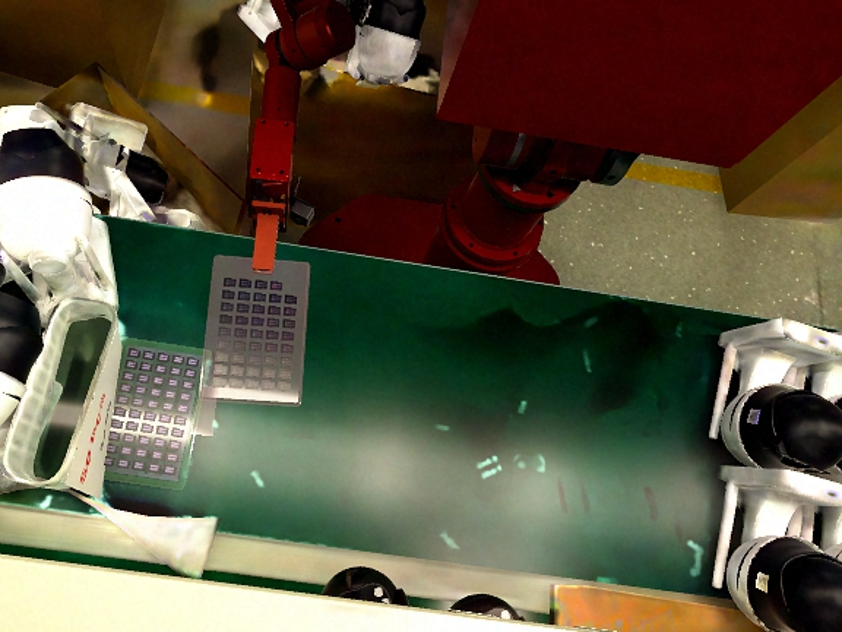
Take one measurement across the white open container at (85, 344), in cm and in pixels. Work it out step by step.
Physical size ≈ 21.4 cm
Edge pixels: (48, 488), (85, 298)
Size in pixels = sqrt((85 - 48)^2 + (488 - 298)^2) = 194 px
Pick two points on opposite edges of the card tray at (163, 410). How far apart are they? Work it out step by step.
Physical size ≈ 16.8 cm
Edge pixels: (152, 487), (173, 344)
Size in pixels = sqrt((173 - 152)^2 + (487 - 344)^2) = 145 px
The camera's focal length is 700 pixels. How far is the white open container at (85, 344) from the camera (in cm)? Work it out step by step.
Depth = focal length * physical size / size in pixels = 700 * 21.4 / 194 = 77.2 cm
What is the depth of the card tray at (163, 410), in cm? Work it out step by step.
Depth = focal length * physical size / size in pixels = 700 * 16.8 / 145 = 81.1 cm
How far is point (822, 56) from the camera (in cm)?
51.6
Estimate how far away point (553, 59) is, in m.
0.552
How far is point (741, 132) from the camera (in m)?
0.608
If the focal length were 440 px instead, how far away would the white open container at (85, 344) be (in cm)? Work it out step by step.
Depth = focal length * physical size / size in pixels = 440 * 21.4 / 194 = 48.5 cm
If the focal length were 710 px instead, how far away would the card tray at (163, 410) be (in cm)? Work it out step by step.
Depth = focal length * physical size / size in pixels = 710 * 16.8 / 145 = 82.3 cm
